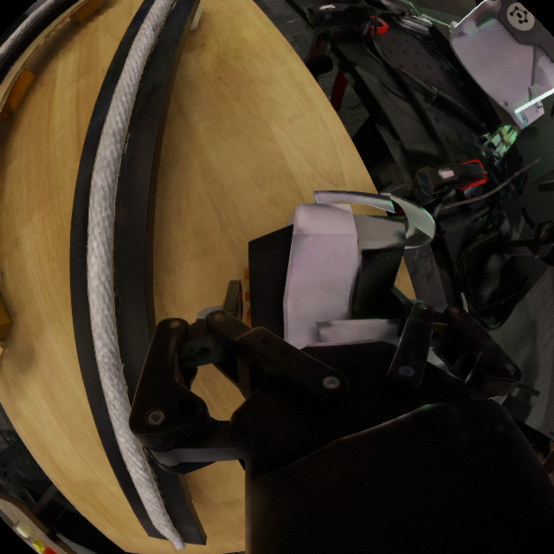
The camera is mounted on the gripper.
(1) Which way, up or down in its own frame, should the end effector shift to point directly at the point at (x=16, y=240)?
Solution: up
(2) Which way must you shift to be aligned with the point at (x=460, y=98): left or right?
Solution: right
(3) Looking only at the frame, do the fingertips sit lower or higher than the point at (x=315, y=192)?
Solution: lower
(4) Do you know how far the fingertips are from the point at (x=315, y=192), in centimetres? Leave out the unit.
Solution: 5.9
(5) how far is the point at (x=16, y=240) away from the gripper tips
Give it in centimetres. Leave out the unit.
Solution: 33.7
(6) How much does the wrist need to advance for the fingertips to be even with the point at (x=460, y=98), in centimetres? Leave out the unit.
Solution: 11.0
